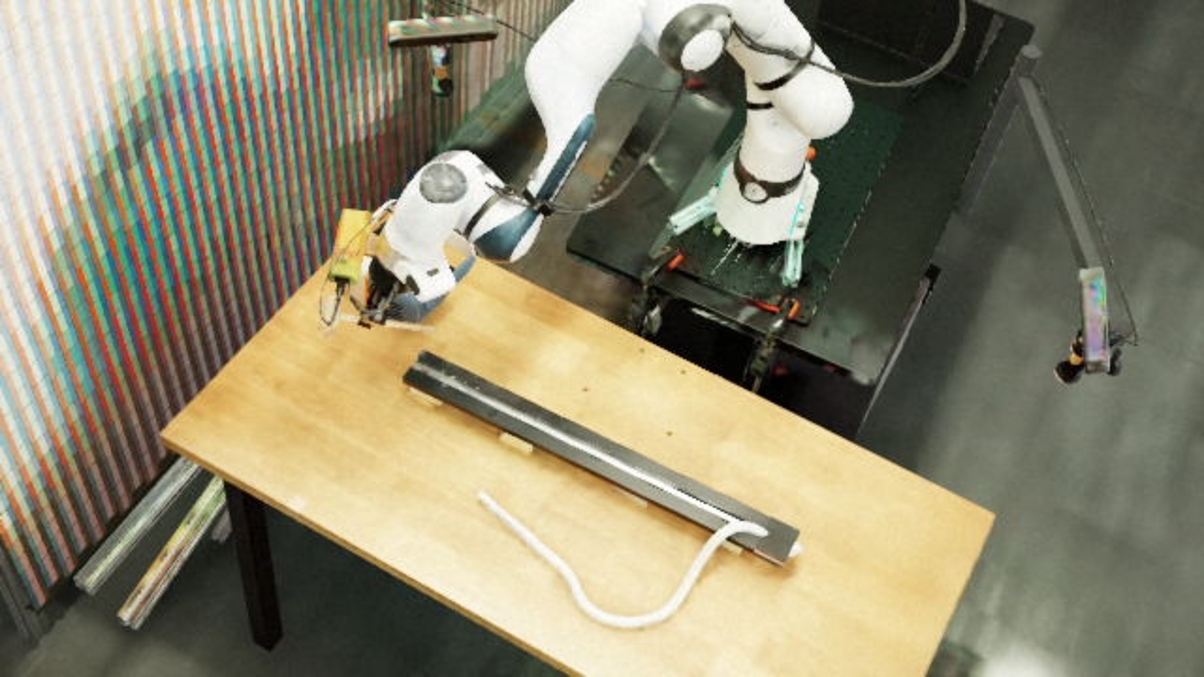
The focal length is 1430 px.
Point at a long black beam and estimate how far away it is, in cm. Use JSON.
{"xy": [427, 373], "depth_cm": 230.9}
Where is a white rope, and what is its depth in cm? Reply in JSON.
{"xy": [491, 504], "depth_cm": 220.5}
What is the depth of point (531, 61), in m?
2.009
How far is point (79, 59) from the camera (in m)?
2.137
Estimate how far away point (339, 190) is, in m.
3.099
